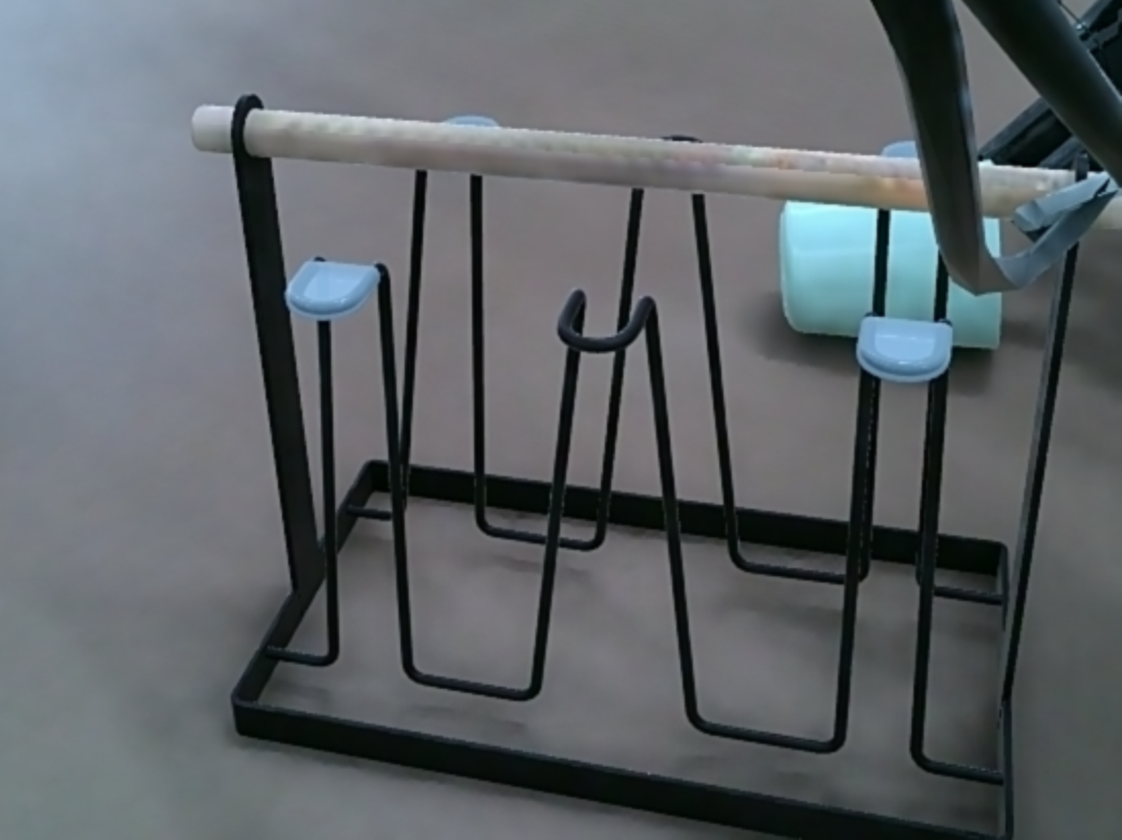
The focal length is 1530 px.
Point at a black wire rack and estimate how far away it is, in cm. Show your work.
Pixel: (458, 142)
Opposite edges: (591, 800), (638, 139)
Span in the image = sqrt((638 - 591)^2 + (800 - 139)^2) = 663 px
Physical span ≈ 18.7 cm
Distance from the camera = focal length * physical span / span in the image = 1530 * 18.7 / 663 = 43.2 cm
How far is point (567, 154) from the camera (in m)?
0.400
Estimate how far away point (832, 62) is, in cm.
91.8
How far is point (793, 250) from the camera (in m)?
0.618
